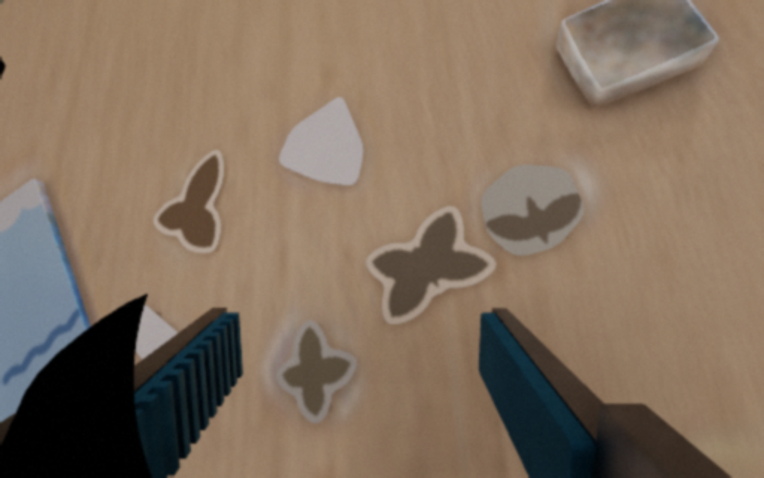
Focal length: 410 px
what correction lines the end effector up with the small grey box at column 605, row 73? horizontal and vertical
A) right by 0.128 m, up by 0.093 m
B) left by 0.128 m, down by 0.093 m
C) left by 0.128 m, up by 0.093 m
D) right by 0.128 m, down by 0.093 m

A) right by 0.128 m, up by 0.093 m

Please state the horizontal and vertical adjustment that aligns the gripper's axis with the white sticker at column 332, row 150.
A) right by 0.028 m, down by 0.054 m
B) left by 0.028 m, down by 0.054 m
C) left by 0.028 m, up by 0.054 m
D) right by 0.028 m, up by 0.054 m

C) left by 0.028 m, up by 0.054 m

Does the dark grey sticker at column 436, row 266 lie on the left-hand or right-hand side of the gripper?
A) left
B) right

B) right

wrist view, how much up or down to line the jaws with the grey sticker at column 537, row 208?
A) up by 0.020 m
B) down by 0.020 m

A) up by 0.020 m

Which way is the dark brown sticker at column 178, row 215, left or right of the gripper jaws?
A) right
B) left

B) left

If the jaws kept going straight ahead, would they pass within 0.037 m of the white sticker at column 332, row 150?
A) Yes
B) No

B) No

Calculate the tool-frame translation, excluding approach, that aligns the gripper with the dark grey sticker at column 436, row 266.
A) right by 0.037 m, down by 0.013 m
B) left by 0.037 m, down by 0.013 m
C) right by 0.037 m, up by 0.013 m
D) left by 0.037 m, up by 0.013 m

A) right by 0.037 m, down by 0.013 m

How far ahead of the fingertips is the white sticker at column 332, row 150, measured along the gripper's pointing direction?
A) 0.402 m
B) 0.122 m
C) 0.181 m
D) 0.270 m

C) 0.181 m

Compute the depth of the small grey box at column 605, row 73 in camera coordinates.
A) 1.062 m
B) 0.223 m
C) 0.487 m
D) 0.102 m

B) 0.223 m

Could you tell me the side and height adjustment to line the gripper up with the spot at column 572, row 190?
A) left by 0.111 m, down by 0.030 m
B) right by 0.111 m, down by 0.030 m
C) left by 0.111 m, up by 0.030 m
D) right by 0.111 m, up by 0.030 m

D) right by 0.111 m, up by 0.030 m

